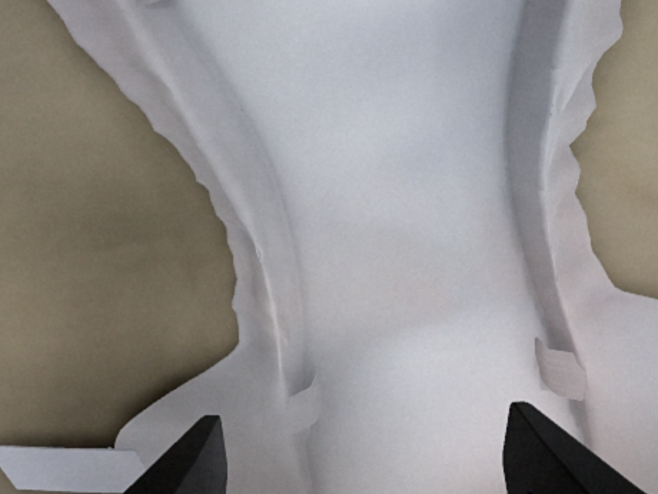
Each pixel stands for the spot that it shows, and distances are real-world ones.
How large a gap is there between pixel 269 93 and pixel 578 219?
0.293 feet

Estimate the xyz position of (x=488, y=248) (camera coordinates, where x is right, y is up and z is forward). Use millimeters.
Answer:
(45, -1, 182)

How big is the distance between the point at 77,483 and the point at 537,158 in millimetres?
199

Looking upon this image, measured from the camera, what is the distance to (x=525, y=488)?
9.9 cm

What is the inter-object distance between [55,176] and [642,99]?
15.6 cm

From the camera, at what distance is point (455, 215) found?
17.6cm

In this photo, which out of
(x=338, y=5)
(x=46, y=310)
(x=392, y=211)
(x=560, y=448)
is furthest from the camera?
(x=46, y=310)

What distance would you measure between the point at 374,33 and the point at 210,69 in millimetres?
40

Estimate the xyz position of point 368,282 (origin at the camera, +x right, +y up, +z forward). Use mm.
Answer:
(11, -10, 188)

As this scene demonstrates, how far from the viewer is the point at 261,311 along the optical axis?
18.5 cm

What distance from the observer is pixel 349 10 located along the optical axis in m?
0.150

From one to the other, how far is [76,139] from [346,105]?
0.238ft

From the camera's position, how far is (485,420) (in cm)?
21.5

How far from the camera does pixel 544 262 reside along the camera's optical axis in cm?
17.4

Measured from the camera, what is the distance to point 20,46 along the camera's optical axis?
163mm

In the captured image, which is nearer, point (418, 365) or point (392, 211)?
point (392, 211)

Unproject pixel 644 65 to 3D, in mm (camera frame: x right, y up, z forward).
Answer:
(77, 44, 161)

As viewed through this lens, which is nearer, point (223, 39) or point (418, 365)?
point (223, 39)

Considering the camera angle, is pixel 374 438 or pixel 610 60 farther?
pixel 374 438

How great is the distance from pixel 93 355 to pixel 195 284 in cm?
4.7

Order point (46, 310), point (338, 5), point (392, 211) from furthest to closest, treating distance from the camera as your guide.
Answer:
1. point (46, 310)
2. point (392, 211)
3. point (338, 5)

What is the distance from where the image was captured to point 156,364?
0.215 meters

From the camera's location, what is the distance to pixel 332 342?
0.200 m
